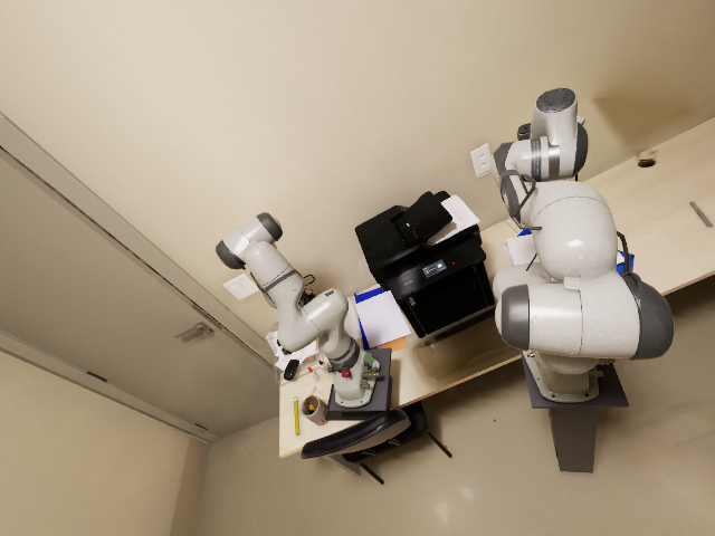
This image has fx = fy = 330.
What's the as-the-crow-flies distance from the chair near (412, 424) to the surface at (474, 123) in centimetres? Digits only.
=> 136
The chair near (412, 424): more than 70cm from the lens or not? True or false?
=> True
Let me check the distance from the black printer near (464, 288) to the papers near (299, 354). Measure in centimetres. Digits only.
=> 88
Find the depth of the papers near (299, 354). Measure in centimetres. Digits only.
=> 168
What's the z-distance of the black printer near (464, 288) from the camera in centimetres? Digits only.
=> 132
i need the depth for the surface at (1, 248)
Measure in centimetres. Digits only.
=> 133
Distance, the surface at (292, 386) to the surface at (1, 248) in centimetres? Digits only.
=> 133
At what distance from the camera does the surface at (158, 230) appear in centimetres? Digits only.
=> 142
